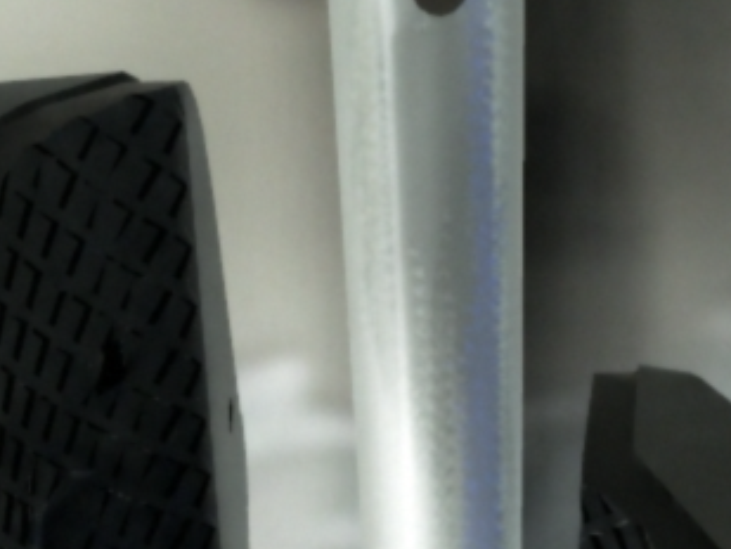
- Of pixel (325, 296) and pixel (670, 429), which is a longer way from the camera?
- Pixel (325, 296)
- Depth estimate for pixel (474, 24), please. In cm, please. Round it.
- 9 cm
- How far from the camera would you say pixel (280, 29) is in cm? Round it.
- 11 cm
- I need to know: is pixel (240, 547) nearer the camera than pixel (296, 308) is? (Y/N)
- Y
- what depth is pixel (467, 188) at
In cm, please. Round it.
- 10 cm
